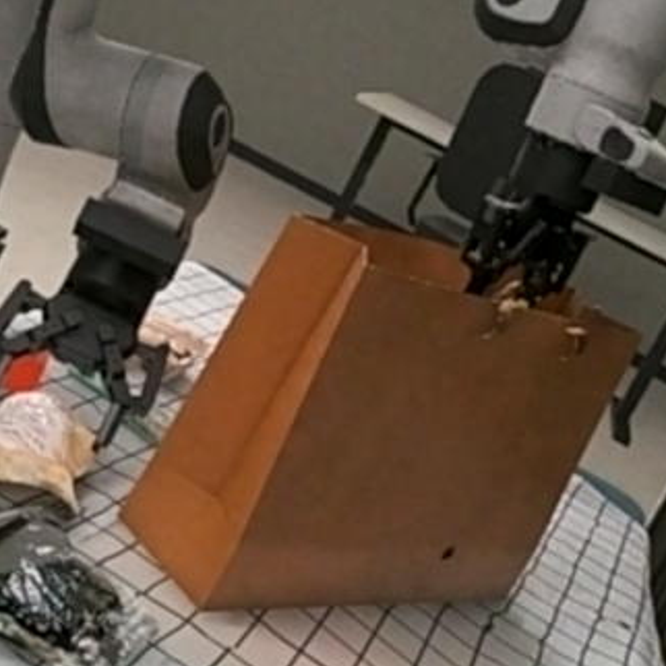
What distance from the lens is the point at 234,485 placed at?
3.286ft

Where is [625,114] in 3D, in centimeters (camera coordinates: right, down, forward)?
(23.7, -17.6, 106.6)

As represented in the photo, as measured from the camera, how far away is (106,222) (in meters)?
1.06

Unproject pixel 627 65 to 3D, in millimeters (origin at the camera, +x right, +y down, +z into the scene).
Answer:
(237, -215, 1056)

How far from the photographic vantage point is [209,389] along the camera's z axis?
3.313 feet

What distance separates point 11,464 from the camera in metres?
0.98

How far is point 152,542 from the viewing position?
1.02 m

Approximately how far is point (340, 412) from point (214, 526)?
13.1cm

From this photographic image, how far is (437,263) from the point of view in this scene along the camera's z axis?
3.775 feet

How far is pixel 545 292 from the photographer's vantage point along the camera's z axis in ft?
3.79

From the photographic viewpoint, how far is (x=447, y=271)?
1161 millimetres

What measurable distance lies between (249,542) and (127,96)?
1.212 feet

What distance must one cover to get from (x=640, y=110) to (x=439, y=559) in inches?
16.26
